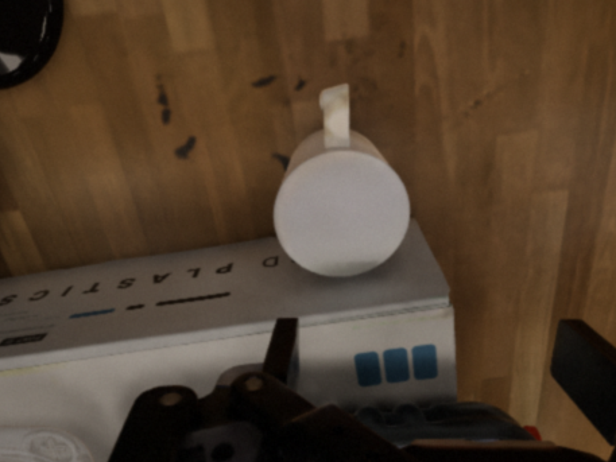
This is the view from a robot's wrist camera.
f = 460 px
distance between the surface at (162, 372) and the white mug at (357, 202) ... 0.14 m
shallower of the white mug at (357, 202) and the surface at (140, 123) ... the white mug at (357, 202)
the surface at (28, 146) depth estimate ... 0.32 m
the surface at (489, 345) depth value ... 0.38 m
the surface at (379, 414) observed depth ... 0.23 m
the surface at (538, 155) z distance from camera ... 0.32 m
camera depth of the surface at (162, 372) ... 0.25 m
